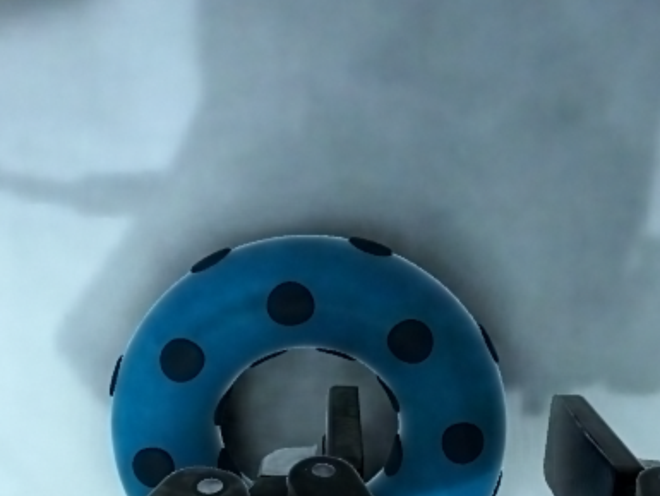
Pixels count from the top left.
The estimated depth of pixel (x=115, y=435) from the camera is 165 mm.
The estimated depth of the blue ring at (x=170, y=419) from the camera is 159 mm.
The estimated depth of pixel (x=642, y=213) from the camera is 178 mm.
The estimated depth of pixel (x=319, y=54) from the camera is 171 mm.
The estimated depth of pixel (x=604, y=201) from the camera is 178 mm.
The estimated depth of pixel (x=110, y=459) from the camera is 191 mm.
